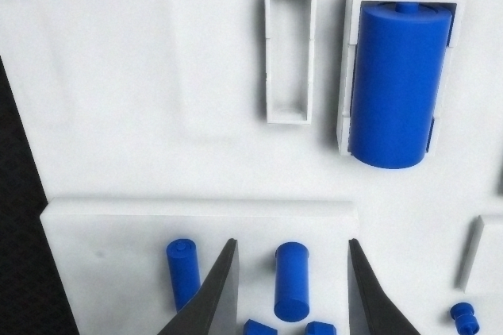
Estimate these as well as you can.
How wide should I open the fingers to get around the short blue cylinder near x=294, y=273 in cm?
Answer: 1.5 cm
How far does the short blue cylinder near x=294, y=273 lie from the point of view of this shot?
[A] 104.0 cm
[B] 61.9 cm
[C] 21.9 cm
[D] 36.8 cm
Answer: [C]
If you measured from the camera, would the stepped blue cylinder near x=466, y=321 or the large blue cylinder near x=405, y=36 be closer?
[A] the stepped blue cylinder
[B] the large blue cylinder
Answer: [B]
The short blue cylinder near x=294, y=273 — real length?
[A] 3.9 cm
[B] 2.5 cm
Answer: [A]
